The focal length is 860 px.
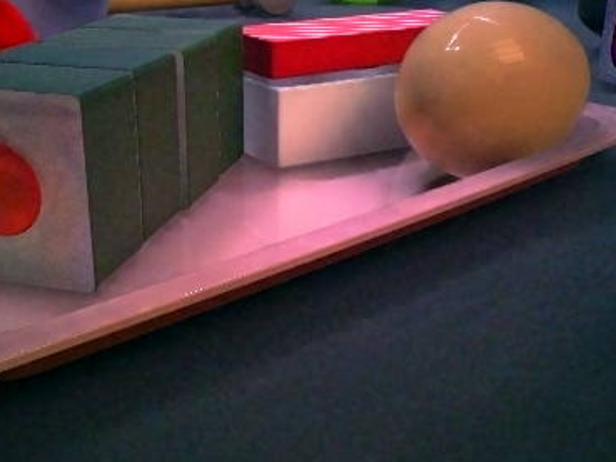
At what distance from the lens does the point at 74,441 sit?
0.12 metres

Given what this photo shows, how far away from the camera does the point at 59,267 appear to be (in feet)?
0.52

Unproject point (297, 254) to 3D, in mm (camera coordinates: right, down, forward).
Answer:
(-2, 4, 150)

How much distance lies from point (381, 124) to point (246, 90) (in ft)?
0.13

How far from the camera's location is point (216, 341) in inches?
5.84

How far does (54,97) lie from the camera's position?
14.4 cm

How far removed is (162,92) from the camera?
0.18m

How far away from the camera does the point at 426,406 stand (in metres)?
0.13

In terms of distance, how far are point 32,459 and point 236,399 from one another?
31 millimetres

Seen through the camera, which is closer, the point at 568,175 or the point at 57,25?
the point at 568,175

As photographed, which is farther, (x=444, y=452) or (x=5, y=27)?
(x=5, y=27)

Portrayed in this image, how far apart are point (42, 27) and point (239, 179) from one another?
0.325ft

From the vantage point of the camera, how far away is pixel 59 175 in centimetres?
15.0

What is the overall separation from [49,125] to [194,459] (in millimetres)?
64

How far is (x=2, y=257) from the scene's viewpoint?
0.16 meters

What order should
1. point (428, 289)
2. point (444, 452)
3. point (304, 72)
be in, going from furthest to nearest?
1. point (304, 72)
2. point (428, 289)
3. point (444, 452)

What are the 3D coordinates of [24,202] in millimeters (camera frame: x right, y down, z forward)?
(-51, -5, 153)
